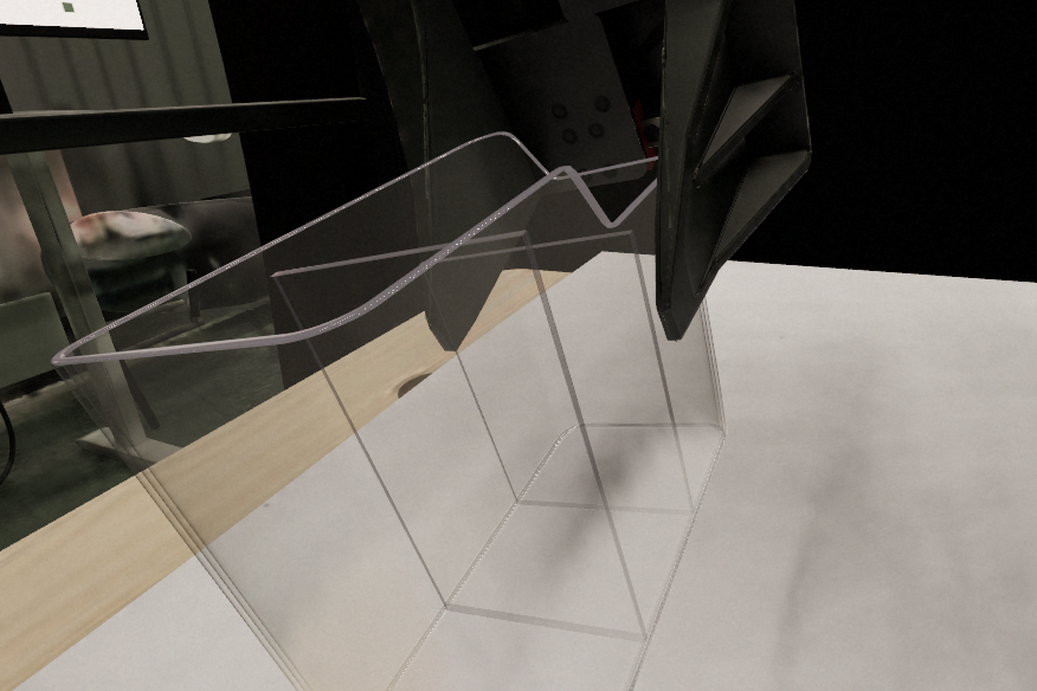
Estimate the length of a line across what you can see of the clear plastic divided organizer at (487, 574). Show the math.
Physical span ≈ 12.5 cm
Edges: (245, 622), (719, 380)
Span in the image = √((719 - 245)² + (622 - 380)²) = 532 px
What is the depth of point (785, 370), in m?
0.34
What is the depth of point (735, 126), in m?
0.16
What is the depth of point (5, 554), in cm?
25.4
